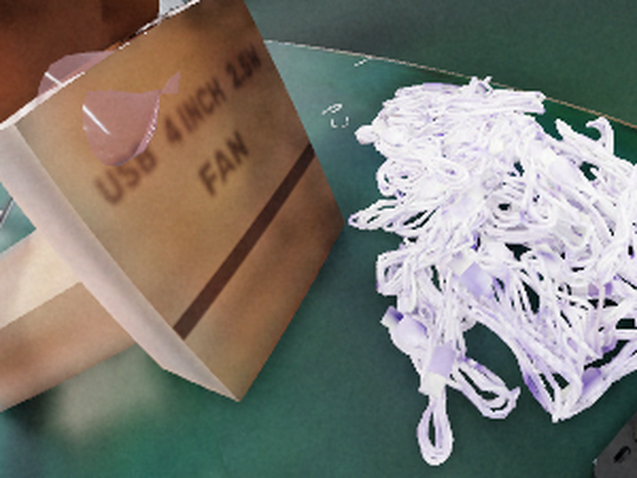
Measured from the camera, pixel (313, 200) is 34.6 centimetres away.
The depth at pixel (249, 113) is 27.2 centimetres.
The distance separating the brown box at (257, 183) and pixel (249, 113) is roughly 4.8 centimetres.
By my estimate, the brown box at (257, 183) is 28.4 centimetres from the camera.
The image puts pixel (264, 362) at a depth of 30.6 centimetres.
